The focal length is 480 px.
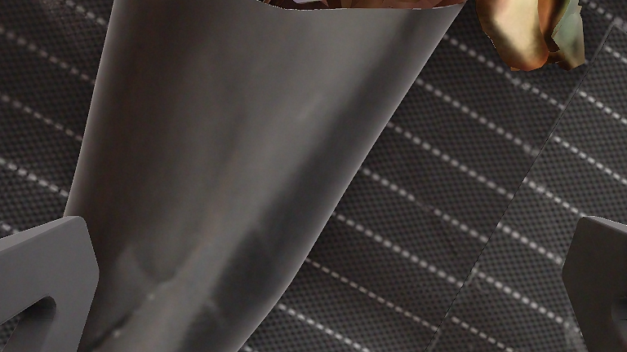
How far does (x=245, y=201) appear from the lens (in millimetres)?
114

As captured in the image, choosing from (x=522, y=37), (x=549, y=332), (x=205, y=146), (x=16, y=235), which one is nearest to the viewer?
(x=16, y=235)

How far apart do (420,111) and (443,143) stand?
0.015 meters

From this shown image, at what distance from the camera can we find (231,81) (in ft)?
0.343

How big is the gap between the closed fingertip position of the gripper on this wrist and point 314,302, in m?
0.097

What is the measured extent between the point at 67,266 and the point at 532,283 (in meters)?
0.169

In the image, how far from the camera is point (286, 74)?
4.16 inches

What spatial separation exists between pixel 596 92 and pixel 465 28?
0.189ft

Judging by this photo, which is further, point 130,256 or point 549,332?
point 549,332

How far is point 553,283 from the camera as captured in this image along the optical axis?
0.618 ft

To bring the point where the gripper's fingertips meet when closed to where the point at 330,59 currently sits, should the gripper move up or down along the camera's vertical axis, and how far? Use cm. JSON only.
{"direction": "up", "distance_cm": 3.9}

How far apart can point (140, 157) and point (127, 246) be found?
0.074ft

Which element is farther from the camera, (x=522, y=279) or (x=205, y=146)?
(x=522, y=279)

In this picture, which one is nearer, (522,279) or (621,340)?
(621,340)

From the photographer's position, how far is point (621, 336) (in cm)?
7.5

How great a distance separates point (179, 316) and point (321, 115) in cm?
6.2

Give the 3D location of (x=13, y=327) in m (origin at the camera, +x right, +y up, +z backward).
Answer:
(-0.106, -0.054, -0.170)

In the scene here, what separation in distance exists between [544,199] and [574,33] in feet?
0.205

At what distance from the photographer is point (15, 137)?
167mm

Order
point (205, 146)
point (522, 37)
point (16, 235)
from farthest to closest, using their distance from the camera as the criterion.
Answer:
point (522, 37)
point (205, 146)
point (16, 235)

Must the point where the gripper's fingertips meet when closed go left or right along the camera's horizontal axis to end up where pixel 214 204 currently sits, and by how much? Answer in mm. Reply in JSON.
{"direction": "left", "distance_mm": 27}

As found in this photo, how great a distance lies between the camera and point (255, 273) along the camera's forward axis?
0.406 feet

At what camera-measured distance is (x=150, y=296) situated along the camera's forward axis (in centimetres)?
11.8

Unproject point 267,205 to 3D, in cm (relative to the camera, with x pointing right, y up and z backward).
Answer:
(-1.1, -0.7, -11.6)

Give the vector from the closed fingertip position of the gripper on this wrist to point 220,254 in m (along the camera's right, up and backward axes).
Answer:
(-0.026, -0.006, -0.028)

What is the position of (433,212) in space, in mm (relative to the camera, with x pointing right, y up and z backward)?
(46, -14, -183)

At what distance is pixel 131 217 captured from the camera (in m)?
0.114
